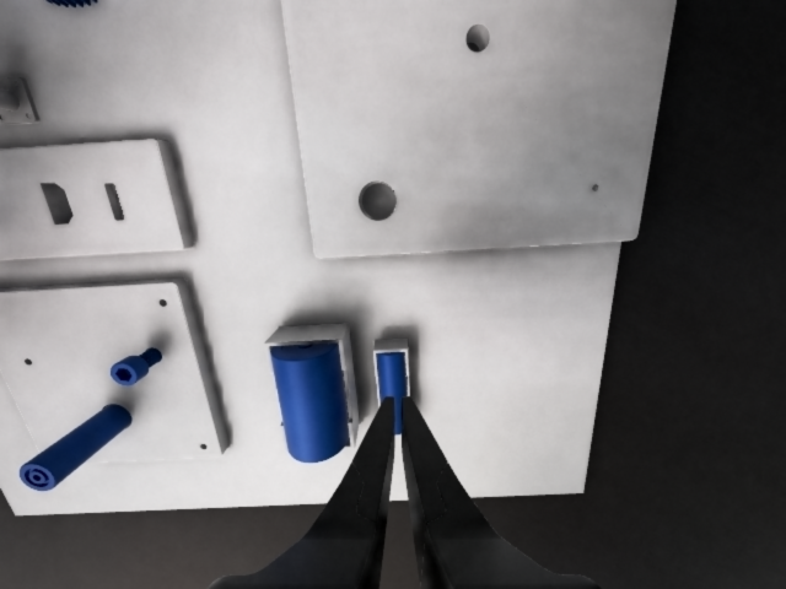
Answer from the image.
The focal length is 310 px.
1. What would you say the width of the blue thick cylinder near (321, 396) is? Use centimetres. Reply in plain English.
The true width of the blue thick cylinder near (321, 396) is 3.1 centimeters.
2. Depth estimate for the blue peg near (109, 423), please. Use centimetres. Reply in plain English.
The blue peg near (109, 423) sits 16.5 centimeters from the camera.
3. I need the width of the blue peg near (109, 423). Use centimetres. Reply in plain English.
The width of the blue peg near (109, 423) is 1.6 centimeters.
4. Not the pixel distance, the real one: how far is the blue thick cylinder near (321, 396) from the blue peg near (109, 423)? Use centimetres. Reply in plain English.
Straight-line distance, the blue thick cylinder near (321, 396) to the blue peg near (109, 423): 12.2 centimeters.
